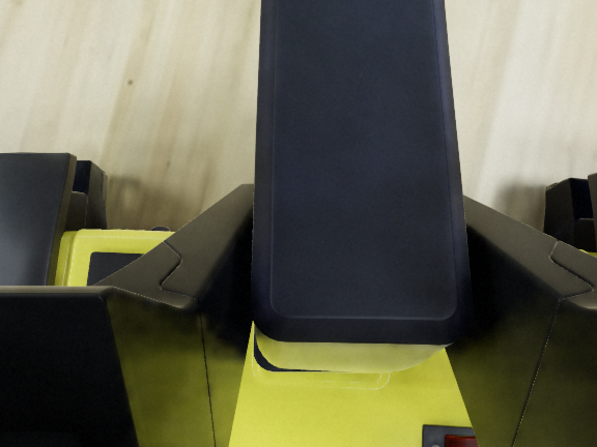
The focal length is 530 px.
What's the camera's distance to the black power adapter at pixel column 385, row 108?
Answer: The camera is 7.9 centimetres from the black power adapter at pixel column 385, row 108.
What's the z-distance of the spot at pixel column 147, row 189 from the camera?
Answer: Maybe 19.6 centimetres.
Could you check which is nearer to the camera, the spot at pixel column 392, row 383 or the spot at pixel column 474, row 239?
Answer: It looks like the spot at pixel column 474, row 239 is nearer.
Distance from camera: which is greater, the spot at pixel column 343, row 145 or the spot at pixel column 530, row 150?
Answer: The spot at pixel column 530, row 150 sits farther back.
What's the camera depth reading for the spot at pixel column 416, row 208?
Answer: Somewhere near 7.4 centimetres.
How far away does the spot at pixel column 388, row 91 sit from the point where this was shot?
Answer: The spot at pixel column 388, row 91 sits about 7.9 centimetres away.
